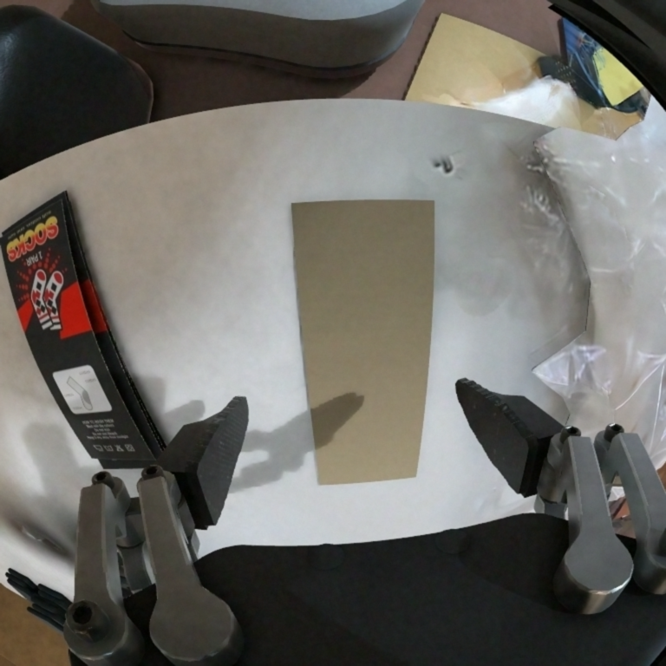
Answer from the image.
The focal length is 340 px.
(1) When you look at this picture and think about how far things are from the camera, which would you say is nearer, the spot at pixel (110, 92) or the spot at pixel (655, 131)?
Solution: Looking at the spot at pixel (110, 92) and the spot at pixel (655, 131), the camera sits closer to the spot at pixel (655, 131).
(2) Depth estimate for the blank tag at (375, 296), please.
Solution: Measured from the camera, the blank tag at (375, 296) is 16.1 centimetres away.
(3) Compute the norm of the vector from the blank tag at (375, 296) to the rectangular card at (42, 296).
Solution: The vector from the blank tag at (375, 296) to the rectangular card at (42, 296) has a length of 19.0 centimetres.
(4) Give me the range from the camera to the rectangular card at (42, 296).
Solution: The rectangular card at (42, 296) is at a depth of 14.3 centimetres.
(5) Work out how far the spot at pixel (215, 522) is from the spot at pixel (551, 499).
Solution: The distance separating the spot at pixel (215, 522) and the spot at pixel (551, 499) is roughly 8.8 centimetres.
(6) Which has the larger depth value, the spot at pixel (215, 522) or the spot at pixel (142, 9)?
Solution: Between the spot at pixel (215, 522) and the spot at pixel (142, 9), the object deeper in the scene is the spot at pixel (142, 9).
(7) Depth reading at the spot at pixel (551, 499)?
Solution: In this image, the depth of the spot at pixel (551, 499) is roughly 6.6 centimetres.
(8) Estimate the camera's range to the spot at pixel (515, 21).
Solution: Judging by eye, the spot at pixel (515, 21) is 44.8 centimetres from the camera.
